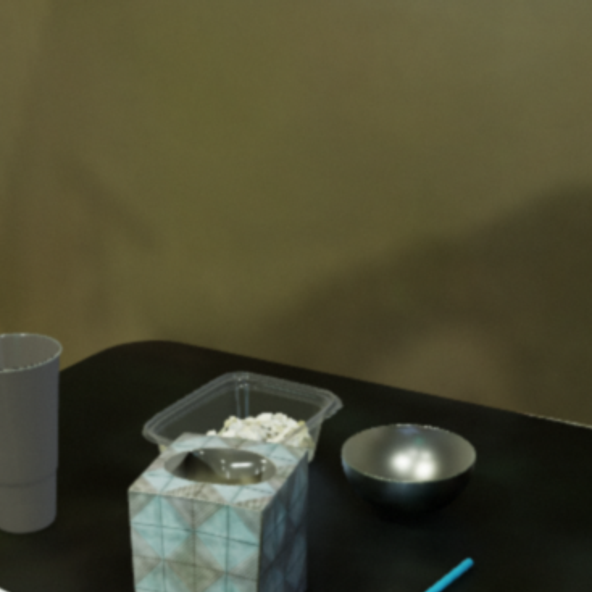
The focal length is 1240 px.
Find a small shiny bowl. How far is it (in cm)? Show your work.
Pixel: (370, 458)
Opposite edges: (345, 471), (472, 471)
Apparent span = 472 - 345 = 127 px
Physical span ≈ 11.4 cm
Distance = focal length · physical span / apparent span = 1240 · 11.4 / 127 = 111.3 cm
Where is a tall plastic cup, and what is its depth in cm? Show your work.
Pixel: (16, 471)
Opposite edges: (8, 332), (8, 531)
Apparent span = 531 - 332 = 199 px
Physical span ≈ 18.7 cm
Distance = focal length · physical span / apparent span = 1240 · 18.7 / 199 = 116.5 cm
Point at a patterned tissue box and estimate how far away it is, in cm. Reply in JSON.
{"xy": [250, 516], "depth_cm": 91.5}
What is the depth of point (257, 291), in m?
1.54
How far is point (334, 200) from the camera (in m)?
1.44
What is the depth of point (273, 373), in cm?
151.5
